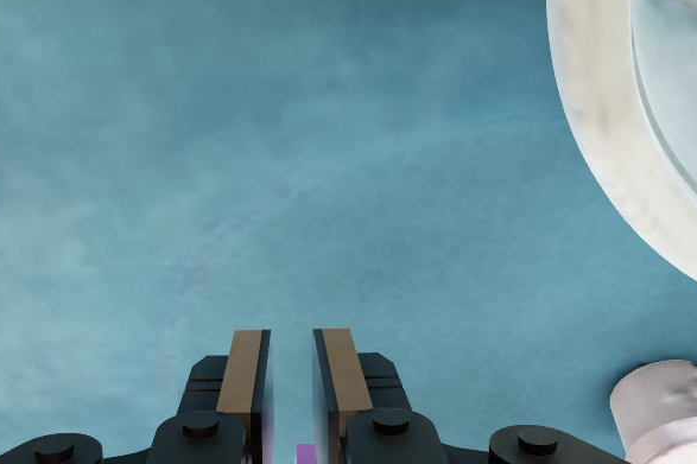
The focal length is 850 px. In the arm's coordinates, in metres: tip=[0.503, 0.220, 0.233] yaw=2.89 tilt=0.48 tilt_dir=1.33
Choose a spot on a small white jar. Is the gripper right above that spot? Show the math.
Small white jar: pixel (644, 406)
Going straight down, the gripper lands at: (283, 1)
Error right in the image: about 0.157 m
Error up in the image: about -0.187 m
Image right, in the arm's axes = (cos(yaw), sin(yaw)) = (cos(2.89), sin(2.89)) = (-0.969, 0.249)
Image up, in the arm's axes = (-sin(yaw), cos(yaw)) = (-0.249, -0.969)
Move = error right * image right + error up * image up = 0.157 * (-0.969, 0.249) + (-0.187) * (-0.249, -0.969) = (-0.106, 0.220) m
Target = tip + move = (0.503, 0.220) + (-0.106, 0.220) = (0.397, 0.440) m
Length of the move = sqrt((-0.106)^2 + 0.220^2) = 0.244 m
Lined up (within 0.02 m)? 0.244 >= 0.02, so no
